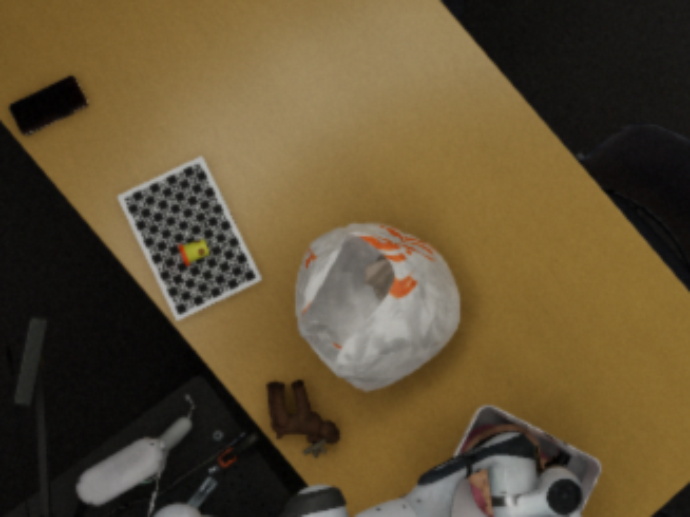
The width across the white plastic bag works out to 0.33 meters.
